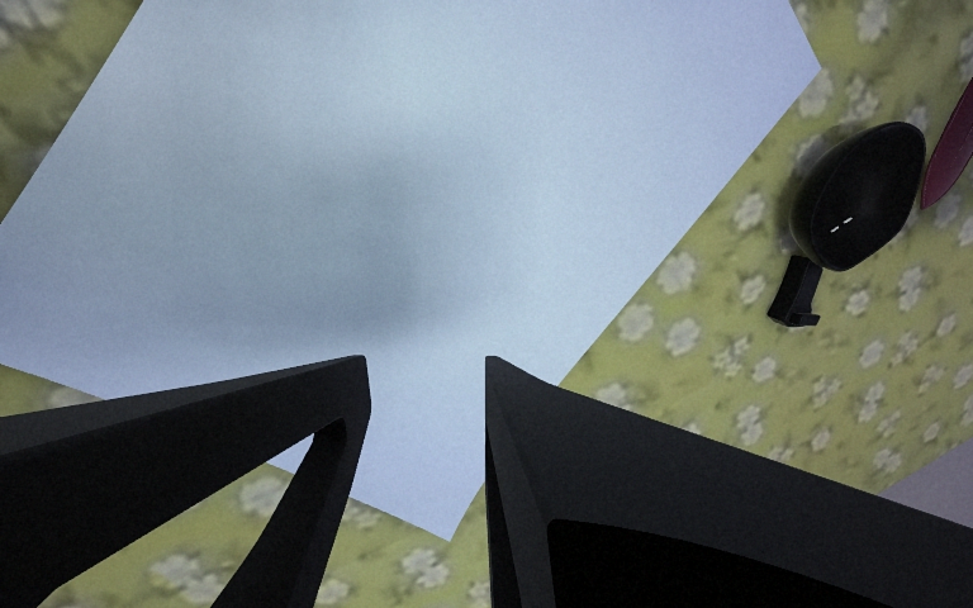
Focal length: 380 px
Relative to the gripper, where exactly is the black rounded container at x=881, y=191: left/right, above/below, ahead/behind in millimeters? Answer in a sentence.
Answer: From the current fingertip position, the black rounded container is reached by moving 228 mm right, 33 mm up and 141 mm forward.
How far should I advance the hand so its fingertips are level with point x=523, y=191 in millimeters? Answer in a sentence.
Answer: Projected onto the approach axis, the distance from the fingertips to point x=523, y=191 comes to 94 mm.
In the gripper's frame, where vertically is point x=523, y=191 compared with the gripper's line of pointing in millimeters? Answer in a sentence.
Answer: In the tool frame, the up-or-down offset from the tool line to point x=523, y=191 is 36 mm up.
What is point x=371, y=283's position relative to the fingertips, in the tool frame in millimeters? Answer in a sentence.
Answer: Expressed in the hand's own frame, the displacement to point x=371, y=283 is 34 mm left, 1 mm up and 76 mm forward.
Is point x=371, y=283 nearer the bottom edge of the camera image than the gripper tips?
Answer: No.
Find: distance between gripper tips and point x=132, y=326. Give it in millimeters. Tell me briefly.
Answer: Point x=132, y=326 lies roughly 126 mm from the fingertips.
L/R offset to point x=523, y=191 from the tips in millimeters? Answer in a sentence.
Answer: Centering the tool tip on point x=523, y=191 calls for a sideways translation of 29 mm right.
